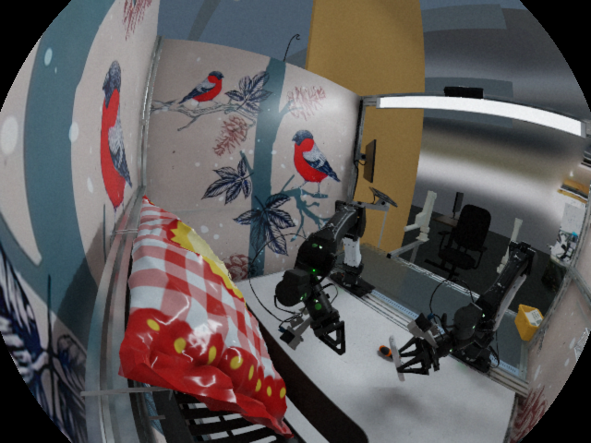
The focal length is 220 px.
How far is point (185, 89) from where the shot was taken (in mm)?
578

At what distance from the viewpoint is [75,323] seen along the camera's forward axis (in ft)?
0.275

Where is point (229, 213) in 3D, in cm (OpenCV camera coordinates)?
(-26.1, -3.1, 83.2)

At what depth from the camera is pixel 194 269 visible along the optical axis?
126 mm

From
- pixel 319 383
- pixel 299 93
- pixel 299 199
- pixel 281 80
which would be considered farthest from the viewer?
pixel 299 199

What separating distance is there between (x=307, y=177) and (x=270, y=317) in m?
0.635

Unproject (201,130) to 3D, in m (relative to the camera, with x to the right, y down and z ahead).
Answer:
(-0.327, -0.317, 0.664)

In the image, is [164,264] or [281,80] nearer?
[164,264]

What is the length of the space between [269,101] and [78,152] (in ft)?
2.522

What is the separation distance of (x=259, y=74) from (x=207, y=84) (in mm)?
208

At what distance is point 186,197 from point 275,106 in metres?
0.494

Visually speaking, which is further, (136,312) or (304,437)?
(304,437)

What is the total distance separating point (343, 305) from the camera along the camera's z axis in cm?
79.4

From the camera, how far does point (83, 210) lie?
0.139 m

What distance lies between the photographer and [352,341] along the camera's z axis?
1.993ft

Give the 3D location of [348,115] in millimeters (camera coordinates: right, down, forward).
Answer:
(285, -568, 1048)

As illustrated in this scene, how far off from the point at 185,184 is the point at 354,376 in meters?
0.814

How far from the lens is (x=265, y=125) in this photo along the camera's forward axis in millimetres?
791

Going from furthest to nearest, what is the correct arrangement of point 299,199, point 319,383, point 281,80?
point 299,199 → point 281,80 → point 319,383

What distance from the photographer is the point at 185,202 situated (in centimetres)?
71.5

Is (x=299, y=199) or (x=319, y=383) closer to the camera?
(x=319, y=383)

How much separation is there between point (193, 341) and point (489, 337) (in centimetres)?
78.0

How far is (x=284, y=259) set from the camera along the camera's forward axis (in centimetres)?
109.8
